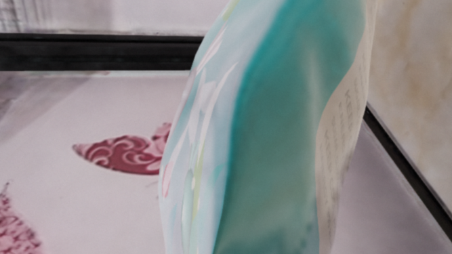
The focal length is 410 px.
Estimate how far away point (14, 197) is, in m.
0.330
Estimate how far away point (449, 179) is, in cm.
27.7
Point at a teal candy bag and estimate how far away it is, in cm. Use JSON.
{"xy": [274, 150], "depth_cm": 4.3}
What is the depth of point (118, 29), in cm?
47.6
